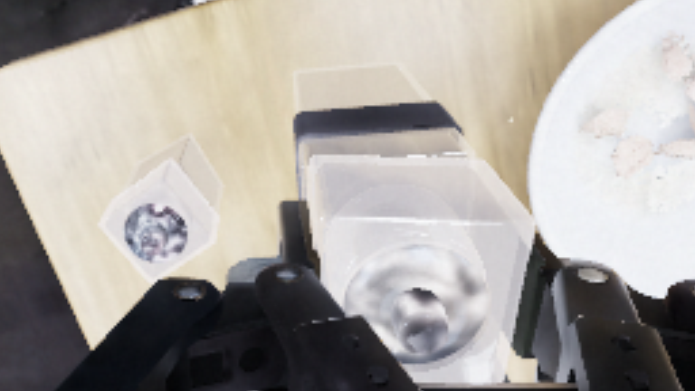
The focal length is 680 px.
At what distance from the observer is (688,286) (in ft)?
0.436

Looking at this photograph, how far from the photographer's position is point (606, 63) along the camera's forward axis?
1.156 ft

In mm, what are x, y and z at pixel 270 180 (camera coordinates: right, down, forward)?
(-44, -8, 365)

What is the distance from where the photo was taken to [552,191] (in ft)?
1.161

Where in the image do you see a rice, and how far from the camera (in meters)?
[658, 188], 0.380 meters

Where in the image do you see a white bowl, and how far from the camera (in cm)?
[690, 243], 37.9 cm

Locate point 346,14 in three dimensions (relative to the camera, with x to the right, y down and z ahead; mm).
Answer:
(-4, -88, 339)

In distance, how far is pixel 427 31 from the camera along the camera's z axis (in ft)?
1.138

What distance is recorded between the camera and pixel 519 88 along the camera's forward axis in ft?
1.191

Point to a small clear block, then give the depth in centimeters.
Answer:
[177, 183], 28.8 centimeters

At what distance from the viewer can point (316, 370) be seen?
9.7 cm

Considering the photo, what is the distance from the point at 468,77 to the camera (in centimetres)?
35.8

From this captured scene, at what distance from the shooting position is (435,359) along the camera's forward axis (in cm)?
15.5
